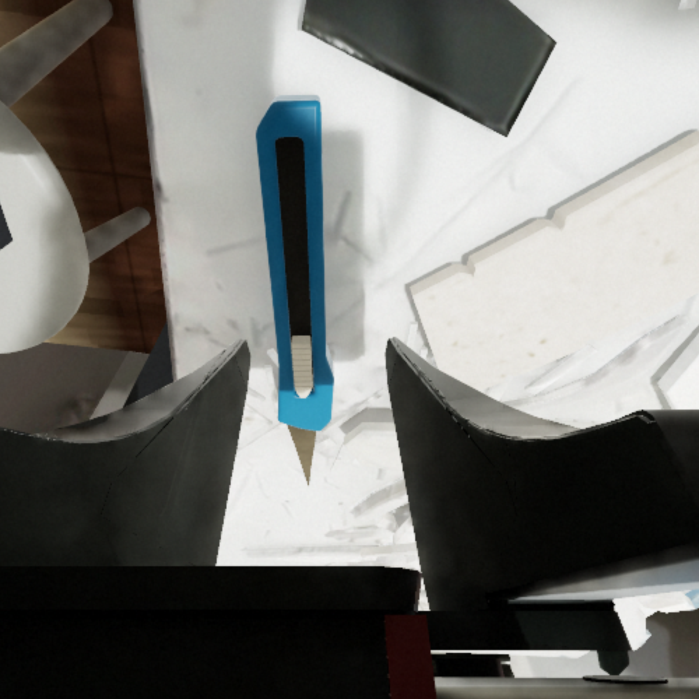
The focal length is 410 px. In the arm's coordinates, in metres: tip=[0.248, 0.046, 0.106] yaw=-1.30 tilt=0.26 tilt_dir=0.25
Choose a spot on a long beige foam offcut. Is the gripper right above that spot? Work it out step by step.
Long beige foam offcut: at (489, 302)
Spot straight below the gripper: (316, 305)
Gap right in the image ≈ 0.070 m
Gap up in the image ≈ -0.004 m
Image right, in the arm's axes = (cos(yaw), sin(yaw)) = (cos(-1.30), sin(-1.30)) = (0.267, -0.964)
Image up, in the arm's axes = (-sin(yaw), cos(yaw)) = (0.964, 0.267)
Move = gap right × image right + gap up × image up = 0.070 × (0.267, -0.964) + (-0.004) × (0.964, 0.267) = (0.015, -0.069) m
Target = tip + move = (0.248, 0.046) + (0.015, -0.069) = (0.263, -0.023) m
Distance to move = √(0.015² + (-0.069)²) = 0.071 m
Lined up (within 0.02 m)? 0.071 ≥ 0.02, so no
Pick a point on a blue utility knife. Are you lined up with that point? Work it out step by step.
Blue utility knife: at (299, 359)
Spot straight below the gripper: (316, 305)
Gap right in the image ≈ -0.007 m
Gap up in the image ≈ -0.027 m
Image right, in the arm's axes = (cos(yaw), sin(yaw)) = (cos(-1.30), sin(-1.30)) = (0.267, -0.964)
Image up, in the arm's axes = (-sin(yaw), cos(yaw)) = (0.964, 0.267)
Move = gap right × image right + gap up × image up = -0.007 × (0.267, -0.964) + (-0.027) × (0.964, 0.267) = (-0.028, 0.000) m
Target = tip + move = (0.248, 0.046) + (-0.028, 0.000) = (0.220, 0.046) m
Distance to move = √((-0.028)² + 0.000²) = 0.028 m
Lined up (within 0.02 m)? 0.028 ≥ 0.02, so no
